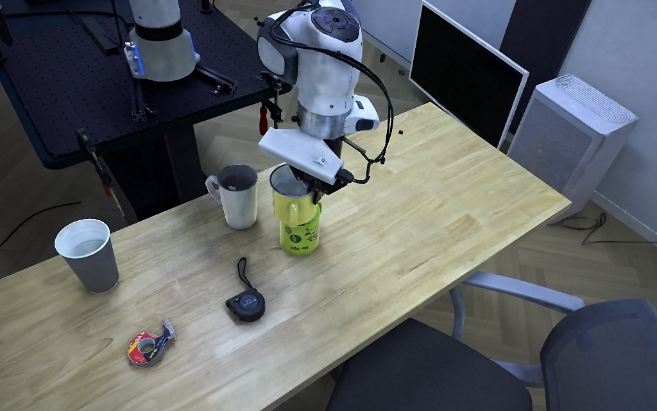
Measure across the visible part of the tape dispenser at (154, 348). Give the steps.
Physical size ≈ 6.2 cm
Endpoints: (144, 330), (160, 359)
Size in the image = √((160 - 144)² + (359 - 330)²) = 33 px
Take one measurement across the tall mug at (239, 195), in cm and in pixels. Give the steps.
Physical size ≈ 13.9 cm
Endpoints: (224, 168), (254, 222)
Size in the image = √((254 - 224)² + (222 - 168)²) = 62 px
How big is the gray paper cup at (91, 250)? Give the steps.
Physical size ≈ 14.8 cm
Endpoints: (70, 223), (117, 283)
Size in the image = √((117 - 70)² + (283 - 223)²) = 76 px
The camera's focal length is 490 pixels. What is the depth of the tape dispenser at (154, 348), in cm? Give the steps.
Distance from the camera = focal length · physical size / size in the image = 490 · 6.2 / 33 = 92.1 cm
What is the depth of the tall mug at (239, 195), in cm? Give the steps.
Distance from the camera = focal length · physical size / size in the image = 490 · 13.9 / 62 = 109.9 cm
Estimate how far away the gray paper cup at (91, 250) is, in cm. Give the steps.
Distance from the camera = focal length · physical size / size in the image = 490 · 14.8 / 76 = 95.4 cm
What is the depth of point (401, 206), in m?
1.175
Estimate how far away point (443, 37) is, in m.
2.309
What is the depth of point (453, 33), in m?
2.234
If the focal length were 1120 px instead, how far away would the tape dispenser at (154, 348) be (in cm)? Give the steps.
Distance from the camera = focal length · physical size / size in the image = 1120 · 6.2 / 33 = 210.4 cm
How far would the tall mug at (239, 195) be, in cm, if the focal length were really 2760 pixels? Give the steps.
Distance from the camera = focal length · physical size / size in the image = 2760 · 13.9 / 62 = 618.8 cm
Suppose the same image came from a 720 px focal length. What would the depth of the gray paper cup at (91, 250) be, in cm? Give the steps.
Distance from the camera = focal length · physical size / size in the image = 720 · 14.8 / 76 = 140.2 cm
